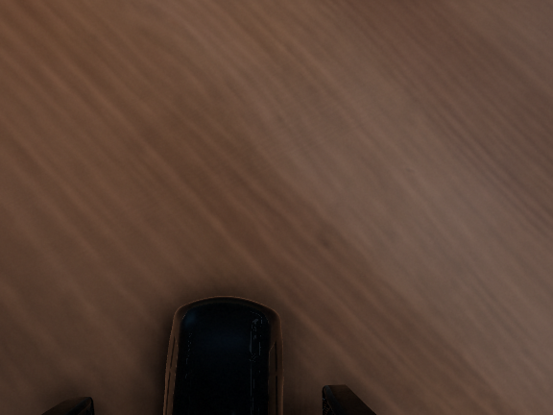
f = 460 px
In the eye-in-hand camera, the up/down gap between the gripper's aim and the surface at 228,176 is 5.6 centimeters up.
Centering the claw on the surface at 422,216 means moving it 6.0 centimeters to the right and 4.4 centimeters up.
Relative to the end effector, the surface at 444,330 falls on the right.
